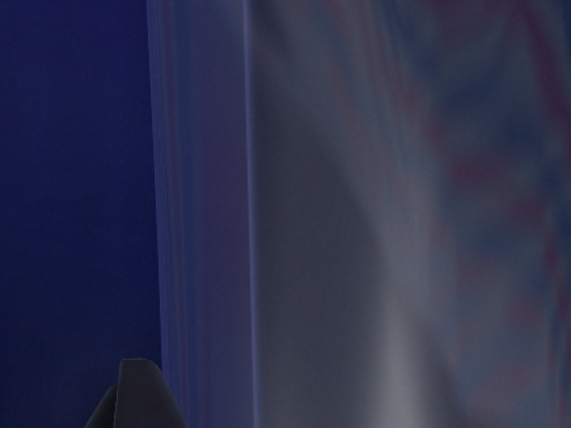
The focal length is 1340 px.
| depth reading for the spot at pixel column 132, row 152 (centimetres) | 15.1 |
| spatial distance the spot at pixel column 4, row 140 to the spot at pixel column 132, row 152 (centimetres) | 1.5 |
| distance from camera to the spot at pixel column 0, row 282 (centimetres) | 14.7 |
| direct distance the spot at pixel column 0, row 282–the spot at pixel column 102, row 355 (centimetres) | 1.4 |
